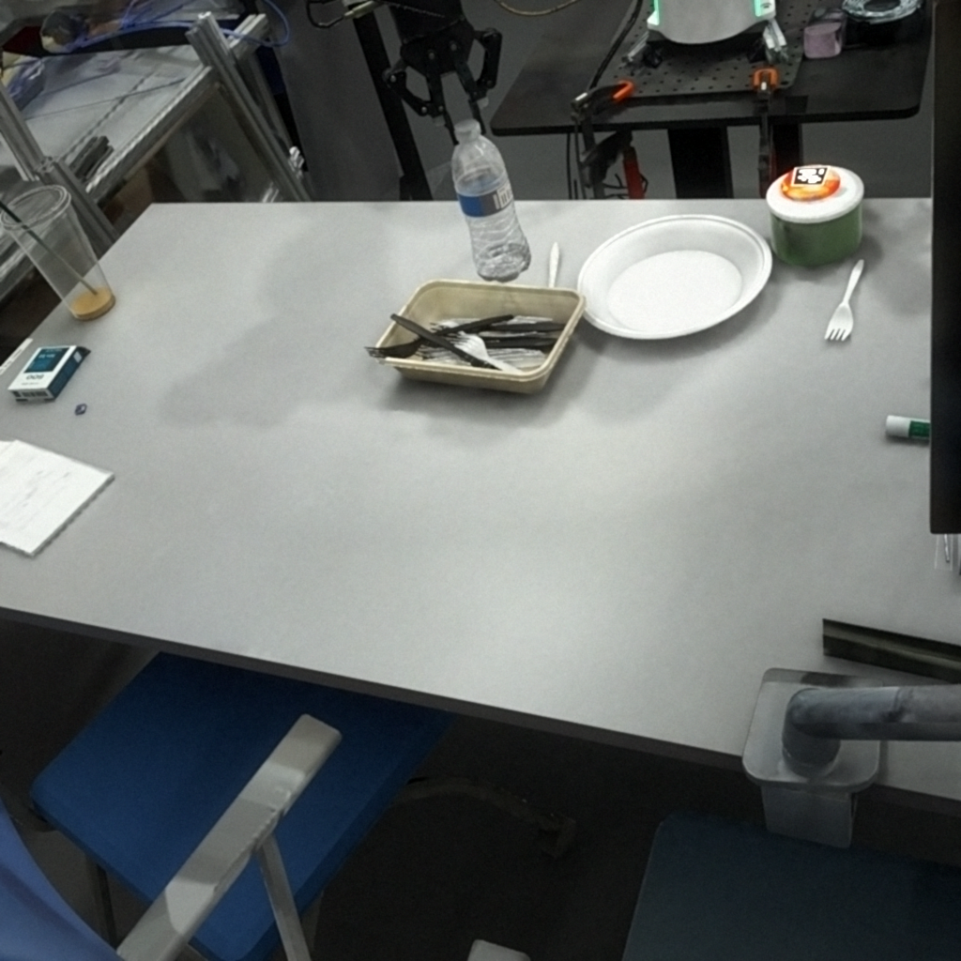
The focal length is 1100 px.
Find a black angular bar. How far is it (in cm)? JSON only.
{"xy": [947, 667], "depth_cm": 84.2}
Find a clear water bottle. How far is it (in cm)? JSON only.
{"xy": [492, 223], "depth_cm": 127.7}
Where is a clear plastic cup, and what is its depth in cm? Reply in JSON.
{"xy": [65, 243], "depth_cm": 146.7}
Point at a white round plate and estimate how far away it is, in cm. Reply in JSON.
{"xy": [690, 296], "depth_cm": 125.9}
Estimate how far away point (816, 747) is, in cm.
77.4
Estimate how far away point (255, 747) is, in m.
1.328
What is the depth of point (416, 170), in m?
2.754
